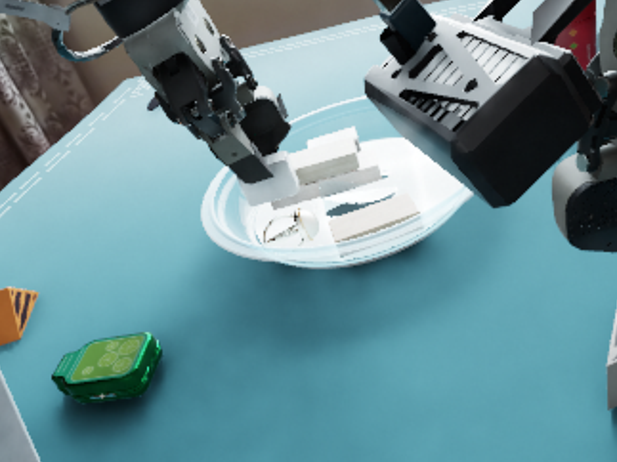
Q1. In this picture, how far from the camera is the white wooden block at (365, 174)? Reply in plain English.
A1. I'd say 483 mm.

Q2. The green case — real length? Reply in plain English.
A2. Maybe 66 mm.

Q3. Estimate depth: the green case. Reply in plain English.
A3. Maybe 375 mm.

